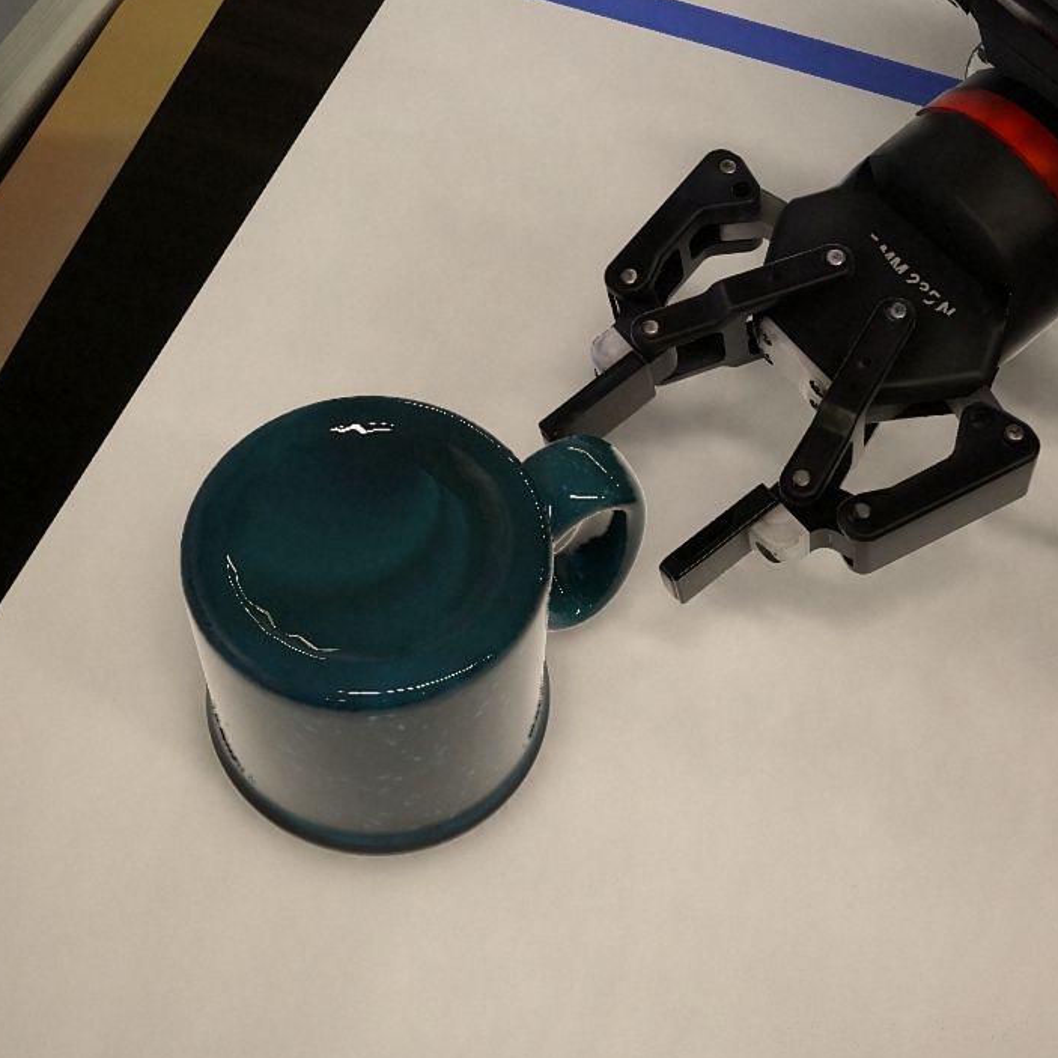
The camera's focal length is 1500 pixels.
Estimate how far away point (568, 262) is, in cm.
56.7
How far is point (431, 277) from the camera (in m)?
0.56
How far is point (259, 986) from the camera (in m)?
0.41
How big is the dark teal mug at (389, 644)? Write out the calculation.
Actual size ≈ 13.0 cm
Edges: (347, 854), (439, 406)
Size in pixels = √((439 - 347)² + (854 - 406)²) = 457 px
